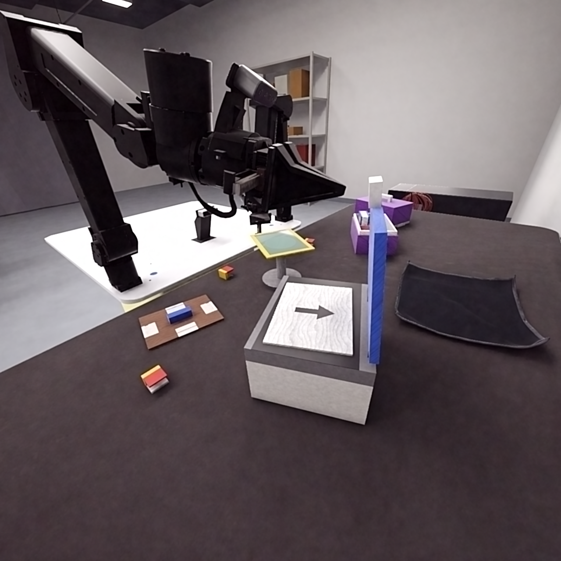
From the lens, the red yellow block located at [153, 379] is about 14.2 inches away.
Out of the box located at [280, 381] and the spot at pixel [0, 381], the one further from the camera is the spot at pixel [0, 381].
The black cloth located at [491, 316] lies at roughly 18.6 inches from the camera.
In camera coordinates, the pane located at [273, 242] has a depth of 22.3 inches.
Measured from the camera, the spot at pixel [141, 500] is 10.1 inches away.
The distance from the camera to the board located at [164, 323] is 19.4 inches.
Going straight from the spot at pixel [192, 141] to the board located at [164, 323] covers 13.8 inches.
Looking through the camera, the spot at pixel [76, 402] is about 14.0 inches away.
